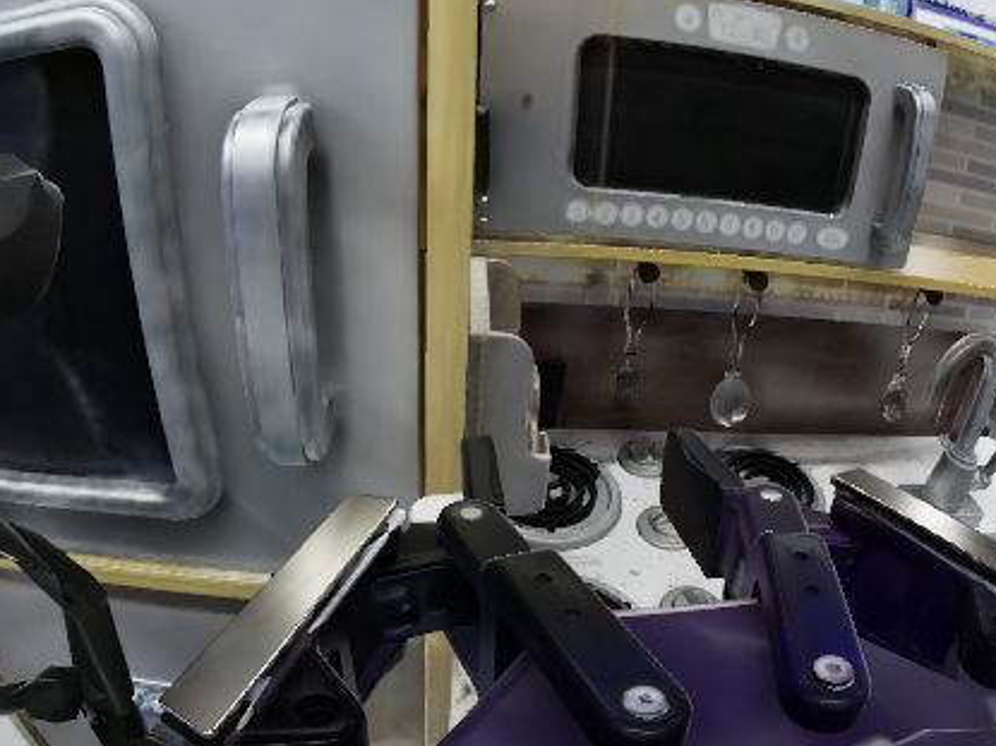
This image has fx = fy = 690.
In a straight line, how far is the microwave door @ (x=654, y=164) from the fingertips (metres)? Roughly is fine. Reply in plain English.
Around 0.29 metres, I'd say.
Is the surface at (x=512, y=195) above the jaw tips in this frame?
Yes.
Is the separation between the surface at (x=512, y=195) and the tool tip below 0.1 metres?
no
